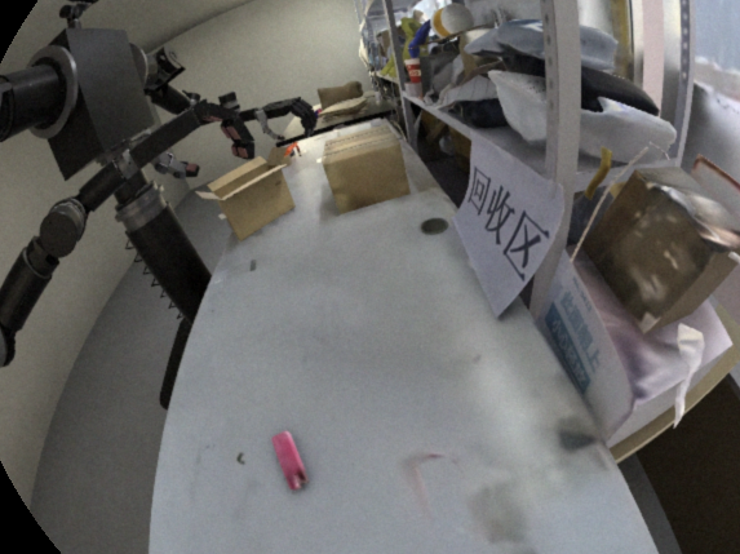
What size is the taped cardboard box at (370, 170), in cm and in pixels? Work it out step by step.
Real size ≈ 18.6 cm
Edge pixels: (329, 183), (404, 161)
Size in pixels = sqrt((404 - 329)^2 + (183 - 161)^2) = 78 px
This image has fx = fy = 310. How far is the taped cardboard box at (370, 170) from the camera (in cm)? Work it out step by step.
Depth = focal length * real size / size in pixels = 310 * 18.6 / 78 = 73.9 cm
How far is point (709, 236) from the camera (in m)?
0.18
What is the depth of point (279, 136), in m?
1.08
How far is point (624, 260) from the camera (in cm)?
28.9
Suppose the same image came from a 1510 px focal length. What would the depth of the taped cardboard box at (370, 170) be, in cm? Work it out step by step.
Depth = focal length * real size / size in pixels = 1510 * 18.6 / 78 = 360.1 cm
